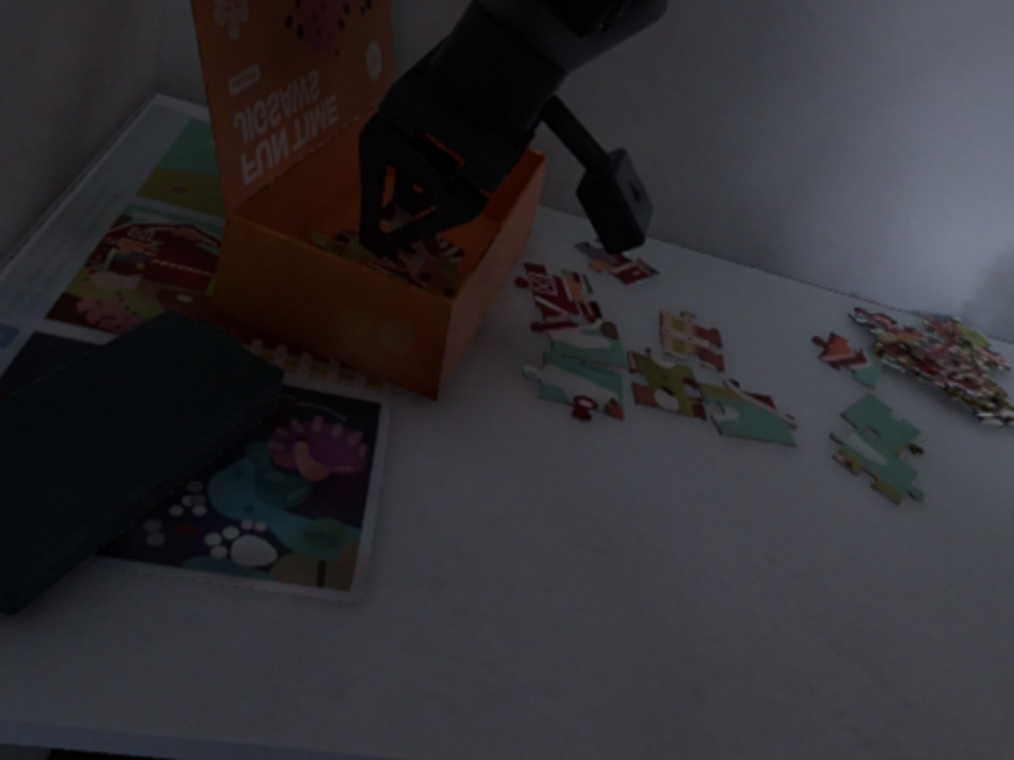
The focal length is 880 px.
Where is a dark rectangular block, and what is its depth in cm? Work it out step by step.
Location: (109, 459)
Edge pixels: (41, 378), (146, 511)
Span in pixels = √((146 − 41)² + (511 − 378)²) = 169 px
True span ≈ 6.7 cm
Depth = focal length × true span ÷ span in pixels = 880 × 6.7 ÷ 169 = 34.9 cm
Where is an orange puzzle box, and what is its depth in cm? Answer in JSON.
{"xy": [275, 52], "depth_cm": 44.0}
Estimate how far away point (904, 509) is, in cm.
53.7
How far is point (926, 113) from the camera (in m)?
0.684
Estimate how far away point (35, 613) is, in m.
0.296
